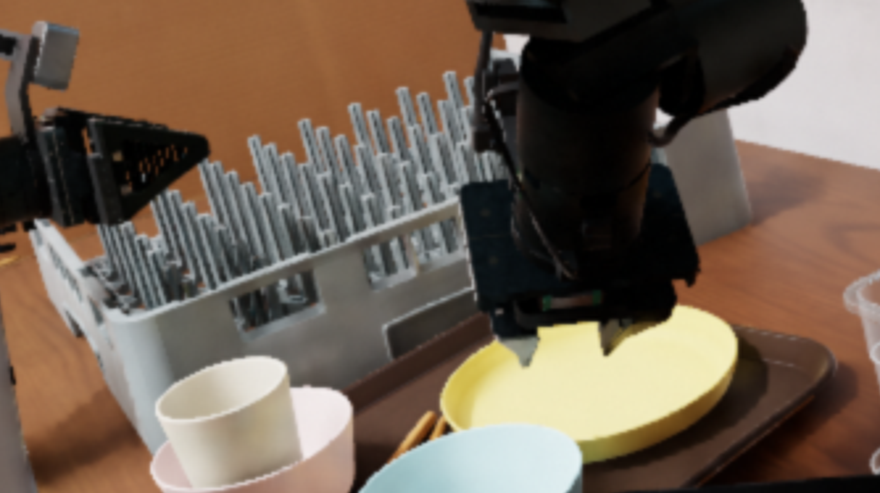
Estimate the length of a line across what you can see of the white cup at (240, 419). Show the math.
Physical size ~ 6.9 cm
Edge pixels: (168, 441), (291, 405)
Size in pixels = sqrt((291 - 168)**2 + (441 - 405)**2) = 128 px
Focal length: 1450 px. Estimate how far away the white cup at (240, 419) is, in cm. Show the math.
Distance from the camera = focal length * physical size / size in pixels = 1450 * 6.9 / 128 = 78.2 cm
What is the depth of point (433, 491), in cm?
78.2
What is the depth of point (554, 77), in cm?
56.9
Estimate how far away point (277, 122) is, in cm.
162.0
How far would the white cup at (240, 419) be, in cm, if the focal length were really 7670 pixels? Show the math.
Distance from the camera = focal length * physical size / size in pixels = 7670 * 6.9 / 128 = 413.5 cm
